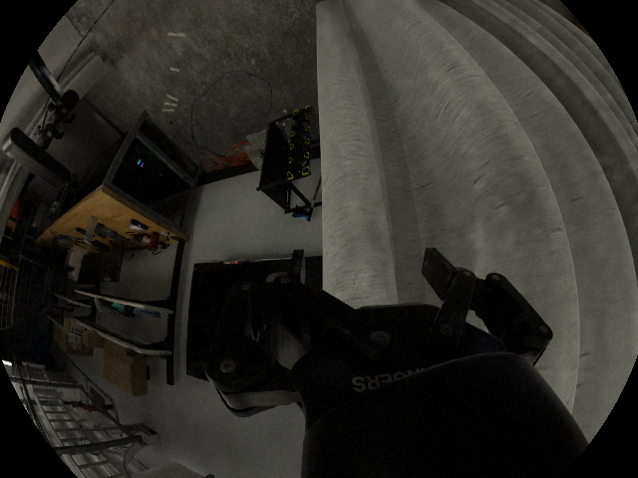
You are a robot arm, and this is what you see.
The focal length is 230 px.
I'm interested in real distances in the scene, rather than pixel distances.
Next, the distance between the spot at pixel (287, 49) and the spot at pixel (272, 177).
85.8 centimeters or so.
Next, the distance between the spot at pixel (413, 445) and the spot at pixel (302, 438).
158.8 centimeters or so.
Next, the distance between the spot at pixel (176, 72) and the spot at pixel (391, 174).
165.7 centimeters or so.
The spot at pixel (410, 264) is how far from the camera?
That's 27.6 centimeters.
